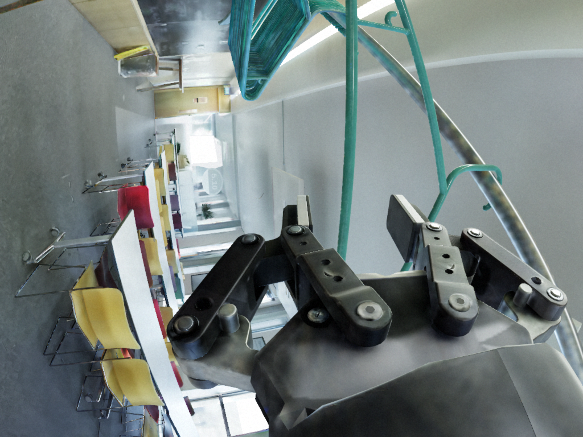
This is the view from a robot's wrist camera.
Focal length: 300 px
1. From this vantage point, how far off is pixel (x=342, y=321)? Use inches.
Approximately 2.8 in
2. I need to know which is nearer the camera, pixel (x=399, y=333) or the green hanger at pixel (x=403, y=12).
Pixel (x=399, y=333)
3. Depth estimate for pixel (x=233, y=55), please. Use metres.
Approximately 0.696 m
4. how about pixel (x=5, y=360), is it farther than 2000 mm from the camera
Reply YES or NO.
NO
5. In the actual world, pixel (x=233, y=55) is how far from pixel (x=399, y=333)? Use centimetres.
Approximately 79.0 cm
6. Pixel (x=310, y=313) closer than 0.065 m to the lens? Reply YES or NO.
NO
